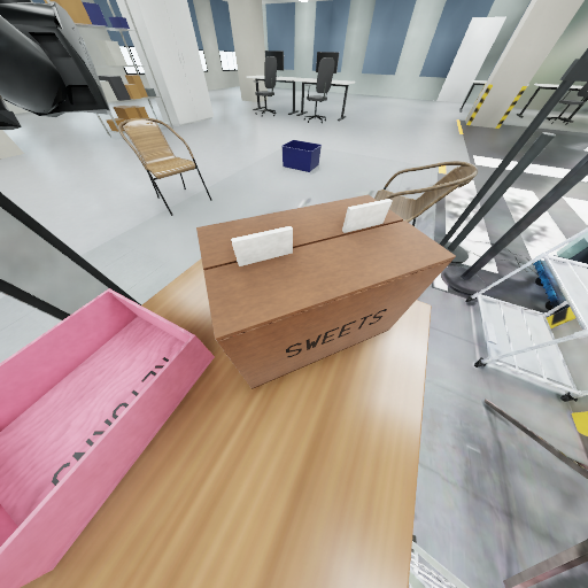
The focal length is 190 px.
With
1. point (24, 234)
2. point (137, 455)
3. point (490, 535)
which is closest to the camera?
point (137, 455)

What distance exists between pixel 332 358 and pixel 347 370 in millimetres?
19

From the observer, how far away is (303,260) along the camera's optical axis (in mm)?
133

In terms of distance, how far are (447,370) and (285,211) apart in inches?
54.53

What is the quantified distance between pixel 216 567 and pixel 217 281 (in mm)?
189

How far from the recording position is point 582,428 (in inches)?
35.52

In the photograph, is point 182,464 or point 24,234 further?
point 24,234

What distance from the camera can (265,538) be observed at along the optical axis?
0.131 metres

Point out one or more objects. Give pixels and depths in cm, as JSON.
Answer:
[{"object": "carton", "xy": [285, 260], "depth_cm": 13.3}, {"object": "post", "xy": [558, 188], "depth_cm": 95.9}, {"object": "chair", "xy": [453, 184], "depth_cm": 110.4}, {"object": "white rack", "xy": [543, 357], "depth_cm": 105.5}]

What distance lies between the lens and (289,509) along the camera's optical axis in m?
0.140

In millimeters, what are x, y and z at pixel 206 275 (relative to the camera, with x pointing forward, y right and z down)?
(123, -58, -12)

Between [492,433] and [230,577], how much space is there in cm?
136.6

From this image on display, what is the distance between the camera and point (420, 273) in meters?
0.138

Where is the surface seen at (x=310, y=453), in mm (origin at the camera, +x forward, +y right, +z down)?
(160, 14, 137)

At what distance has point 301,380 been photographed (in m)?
0.196

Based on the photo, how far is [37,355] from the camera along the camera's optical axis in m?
0.163

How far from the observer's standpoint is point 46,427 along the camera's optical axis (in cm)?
16.2

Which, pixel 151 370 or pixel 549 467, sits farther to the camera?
pixel 549 467
